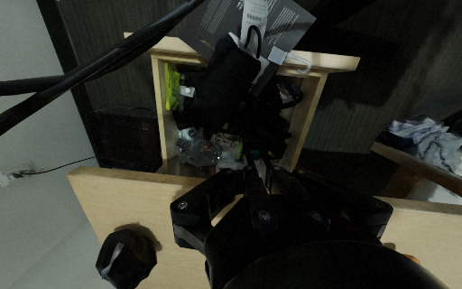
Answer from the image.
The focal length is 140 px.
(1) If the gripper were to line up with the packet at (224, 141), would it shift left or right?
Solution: Left.
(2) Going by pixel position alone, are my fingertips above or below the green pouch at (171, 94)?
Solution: Below.
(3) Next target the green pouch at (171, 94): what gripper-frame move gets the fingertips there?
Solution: 157 mm to the left / 79 mm up / 177 mm forward.
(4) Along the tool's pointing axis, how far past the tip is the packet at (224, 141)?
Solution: 229 mm.
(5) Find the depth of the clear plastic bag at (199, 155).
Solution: 386 mm.
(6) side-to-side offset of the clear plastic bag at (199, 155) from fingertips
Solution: 111 mm to the left.
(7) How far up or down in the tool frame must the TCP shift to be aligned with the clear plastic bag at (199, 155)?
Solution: 78 mm down.
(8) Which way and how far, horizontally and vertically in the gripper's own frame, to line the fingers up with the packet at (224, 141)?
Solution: 46 mm to the left / 46 mm down.
